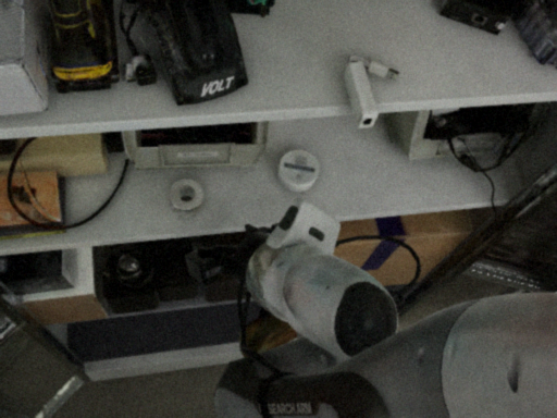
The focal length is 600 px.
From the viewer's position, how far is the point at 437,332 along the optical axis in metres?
0.402

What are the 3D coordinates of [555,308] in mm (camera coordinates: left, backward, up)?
(-156, -336, -56)

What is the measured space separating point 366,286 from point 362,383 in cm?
13.6

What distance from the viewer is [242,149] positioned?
2.928 ft

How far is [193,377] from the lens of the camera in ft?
6.032

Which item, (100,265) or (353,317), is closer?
(353,317)

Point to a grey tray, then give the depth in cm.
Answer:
(231,154), 90.4 cm

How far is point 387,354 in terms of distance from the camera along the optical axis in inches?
16.82

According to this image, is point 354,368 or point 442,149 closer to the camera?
point 354,368

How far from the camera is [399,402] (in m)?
0.408

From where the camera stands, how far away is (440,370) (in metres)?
0.383

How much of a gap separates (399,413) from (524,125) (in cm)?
68.0

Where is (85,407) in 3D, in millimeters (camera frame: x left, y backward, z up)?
(571, -1767, -587)

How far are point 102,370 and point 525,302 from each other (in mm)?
1495

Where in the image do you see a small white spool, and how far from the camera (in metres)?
(176, 204), 0.894 metres

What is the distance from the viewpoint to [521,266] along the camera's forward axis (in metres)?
1.145

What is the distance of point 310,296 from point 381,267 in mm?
696

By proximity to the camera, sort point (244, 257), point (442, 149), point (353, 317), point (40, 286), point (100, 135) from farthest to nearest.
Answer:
point (40, 286) > point (442, 149) > point (100, 135) > point (244, 257) > point (353, 317)

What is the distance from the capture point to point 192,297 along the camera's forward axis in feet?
4.204
